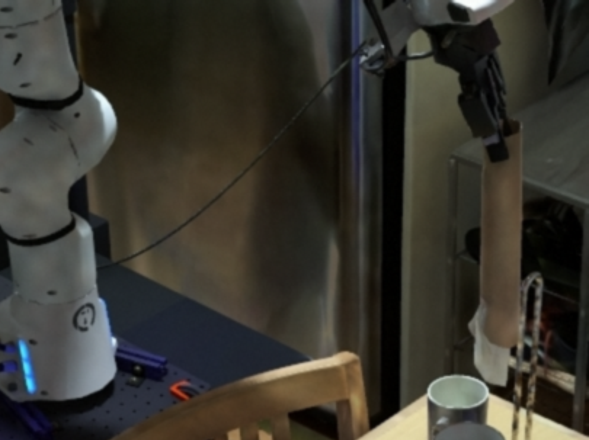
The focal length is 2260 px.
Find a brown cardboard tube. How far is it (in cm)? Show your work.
Location: (505, 183)
Edge pixels: (491, 383), (500, 161)
Span in the image = √((500 - 491)² + (383 - 161)²) = 222 px
Physical span ≈ 25.9 cm
Distance from the camera = focal length · physical span / span in the image = 2260 · 25.9 / 222 = 263.7 cm
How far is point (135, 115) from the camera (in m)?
4.147
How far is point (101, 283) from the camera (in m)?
3.326
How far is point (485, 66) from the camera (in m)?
2.487
